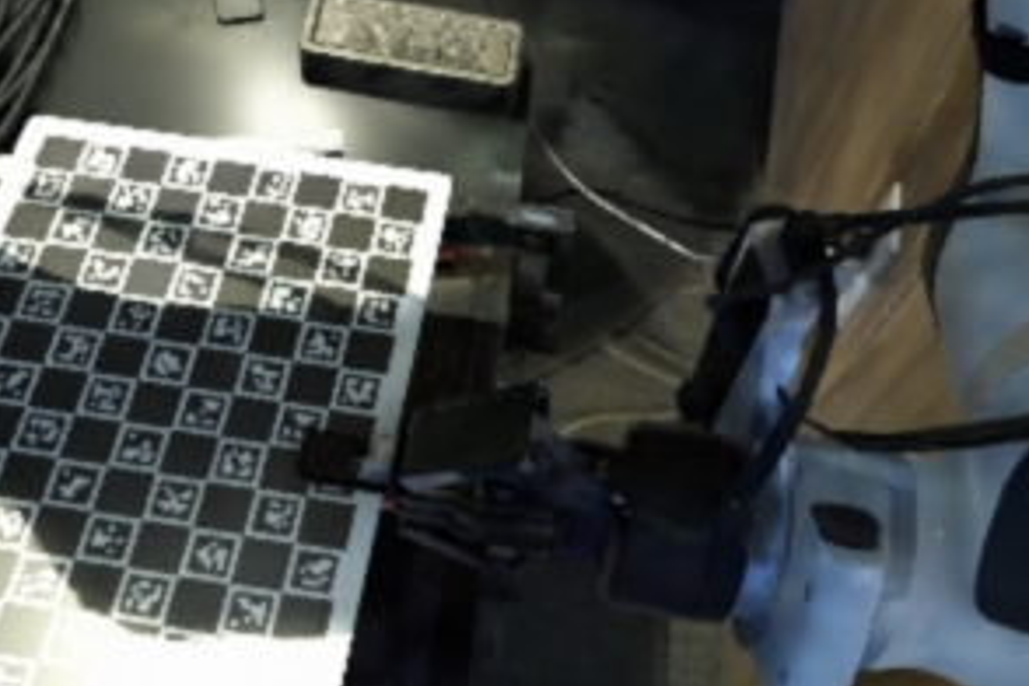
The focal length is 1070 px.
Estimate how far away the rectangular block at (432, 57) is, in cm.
61.6
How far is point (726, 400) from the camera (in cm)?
46.0
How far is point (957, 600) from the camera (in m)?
0.38
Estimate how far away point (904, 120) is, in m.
1.02
